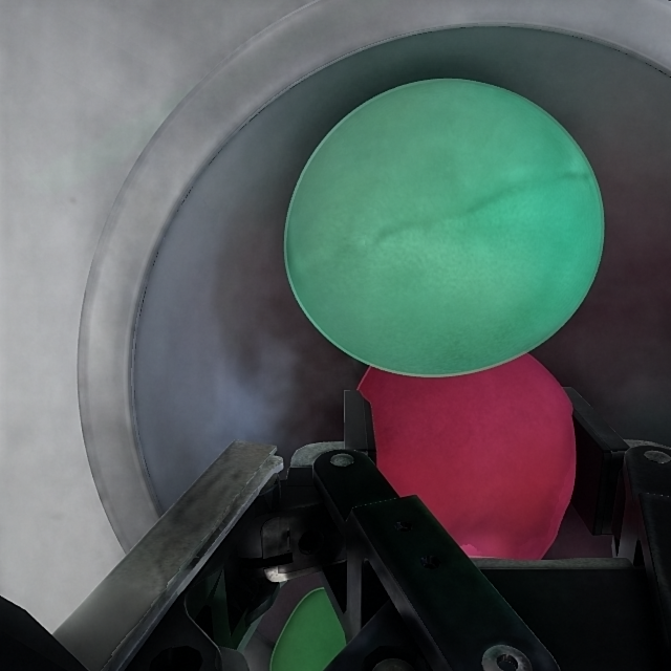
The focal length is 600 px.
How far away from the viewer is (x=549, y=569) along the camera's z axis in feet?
0.306

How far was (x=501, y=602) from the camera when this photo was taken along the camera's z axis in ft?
0.254

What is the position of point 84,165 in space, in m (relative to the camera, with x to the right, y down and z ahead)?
(-0.049, -0.033, 0.116)

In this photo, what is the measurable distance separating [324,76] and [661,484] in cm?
10.1

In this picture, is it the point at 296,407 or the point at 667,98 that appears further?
the point at 296,407

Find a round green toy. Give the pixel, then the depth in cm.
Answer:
[409,278], 10.9 cm

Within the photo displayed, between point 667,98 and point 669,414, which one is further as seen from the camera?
point 669,414

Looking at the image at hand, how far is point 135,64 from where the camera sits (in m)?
0.113

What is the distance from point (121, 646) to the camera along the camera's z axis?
71 mm

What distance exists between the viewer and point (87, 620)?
0.247 feet

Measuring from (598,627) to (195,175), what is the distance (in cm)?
10.1

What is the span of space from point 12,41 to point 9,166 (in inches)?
0.90

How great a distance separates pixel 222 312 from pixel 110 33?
69 mm

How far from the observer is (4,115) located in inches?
4.50

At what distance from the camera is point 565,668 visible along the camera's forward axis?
75 mm

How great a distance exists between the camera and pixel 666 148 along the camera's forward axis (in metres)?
0.135

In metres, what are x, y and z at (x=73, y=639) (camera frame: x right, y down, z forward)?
(-0.032, 0.037, 0.072)

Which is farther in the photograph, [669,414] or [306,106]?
[669,414]
